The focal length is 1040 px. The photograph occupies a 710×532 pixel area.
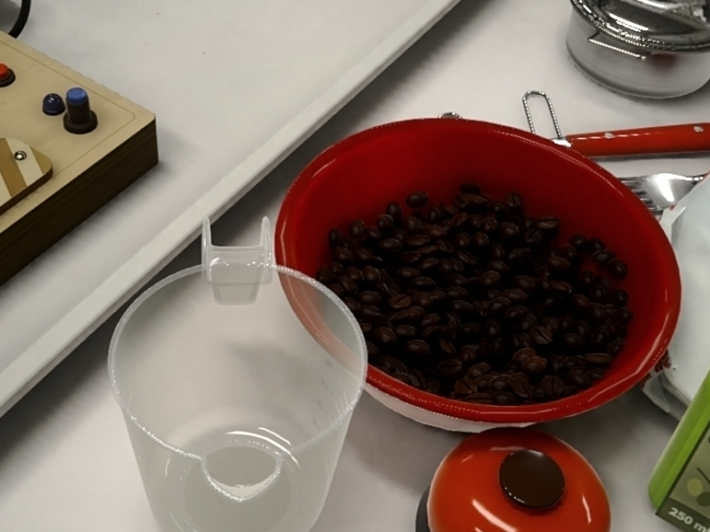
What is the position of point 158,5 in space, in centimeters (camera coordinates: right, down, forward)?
(-11.3, -15.1, 60.0)

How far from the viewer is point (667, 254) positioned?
424mm

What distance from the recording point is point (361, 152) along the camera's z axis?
1.495 feet

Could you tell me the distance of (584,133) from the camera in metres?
0.544

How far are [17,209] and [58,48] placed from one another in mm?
158

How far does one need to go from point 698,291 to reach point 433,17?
0.222 m

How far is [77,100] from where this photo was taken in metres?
0.464

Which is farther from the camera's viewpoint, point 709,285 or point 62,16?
point 62,16

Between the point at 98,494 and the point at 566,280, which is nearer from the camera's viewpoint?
the point at 98,494

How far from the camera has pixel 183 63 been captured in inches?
22.20

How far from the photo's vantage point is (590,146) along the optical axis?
539mm

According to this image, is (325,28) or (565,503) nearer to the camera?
(565,503)

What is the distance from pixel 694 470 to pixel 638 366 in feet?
0.135

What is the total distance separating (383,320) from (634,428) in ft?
0.373

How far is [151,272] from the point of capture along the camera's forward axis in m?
0.431

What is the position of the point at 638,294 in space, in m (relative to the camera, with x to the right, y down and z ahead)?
(0.116, 0.012, 0.428)

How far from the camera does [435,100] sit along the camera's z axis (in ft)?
1.869

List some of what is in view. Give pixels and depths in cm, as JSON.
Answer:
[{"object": "green bottle", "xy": [708, 470], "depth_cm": 36.8}, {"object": "clear measuring cup", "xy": [250, 481], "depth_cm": 39.8}, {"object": "small red kitchenware", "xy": [535, 522], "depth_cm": 35.4}]
